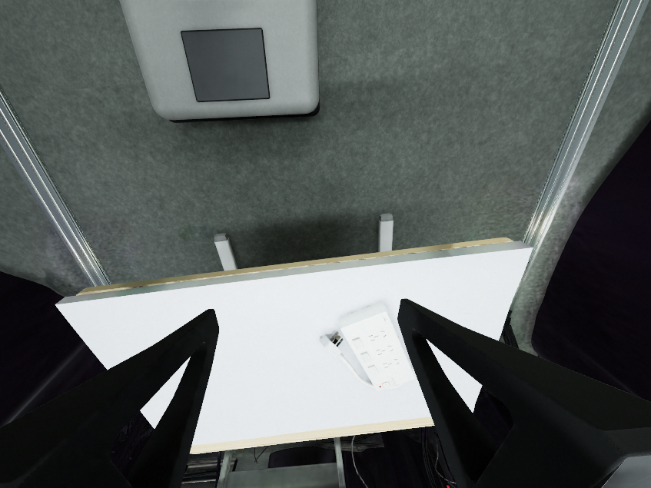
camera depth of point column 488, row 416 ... 144.5cm
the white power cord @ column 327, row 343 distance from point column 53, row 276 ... 140.0cm
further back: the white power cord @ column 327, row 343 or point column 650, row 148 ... point column 650, row 148
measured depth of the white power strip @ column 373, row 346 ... 44.9cm
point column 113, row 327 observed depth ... 39.9cm
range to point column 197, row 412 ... 8.8cm
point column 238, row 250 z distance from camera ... 106.0cm
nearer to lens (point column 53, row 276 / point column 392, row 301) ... point column 392, row 301
